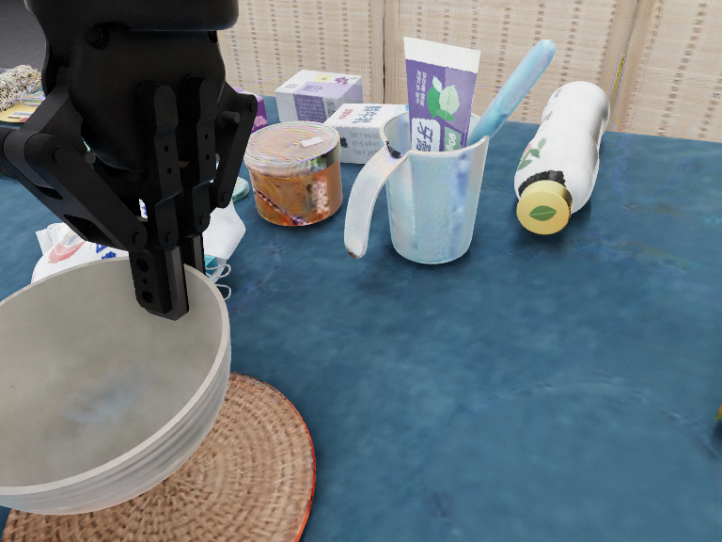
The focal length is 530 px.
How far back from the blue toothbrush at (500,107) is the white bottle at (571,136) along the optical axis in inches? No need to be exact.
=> 4 inches.
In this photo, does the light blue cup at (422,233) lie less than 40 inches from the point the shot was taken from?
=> Yes.
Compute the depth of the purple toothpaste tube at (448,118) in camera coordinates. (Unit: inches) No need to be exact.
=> 14 inches.
